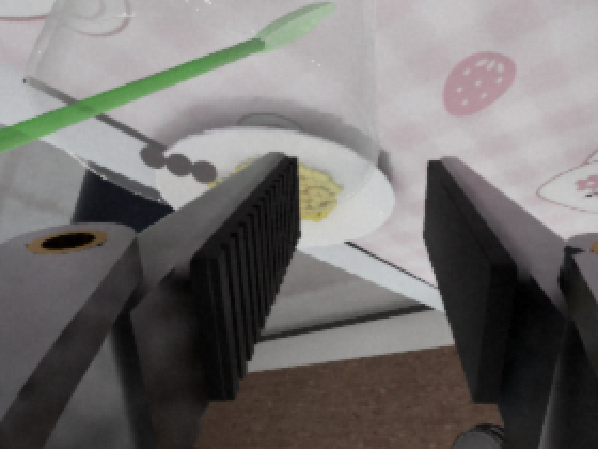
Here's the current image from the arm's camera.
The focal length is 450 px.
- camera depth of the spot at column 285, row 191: 9.5cm
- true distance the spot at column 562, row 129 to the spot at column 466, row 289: 23.1cm
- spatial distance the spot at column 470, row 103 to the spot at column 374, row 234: 17.5cm
